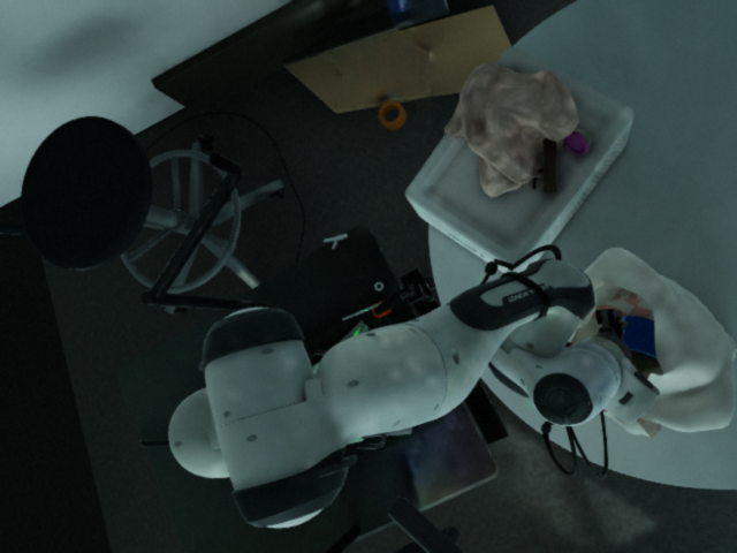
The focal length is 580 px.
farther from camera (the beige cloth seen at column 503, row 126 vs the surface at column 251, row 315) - The beige cloth seen at column 503, row 126
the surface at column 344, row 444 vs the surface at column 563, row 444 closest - The surface at column 344, row 444
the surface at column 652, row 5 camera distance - 1169 millimeters
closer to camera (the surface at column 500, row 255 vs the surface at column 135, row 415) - The surface at column 500, row 255
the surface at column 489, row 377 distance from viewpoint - 1196 millimeters
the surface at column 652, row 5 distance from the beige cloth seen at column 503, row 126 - 475 millimeters
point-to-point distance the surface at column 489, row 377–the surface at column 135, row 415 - 885 millimeters
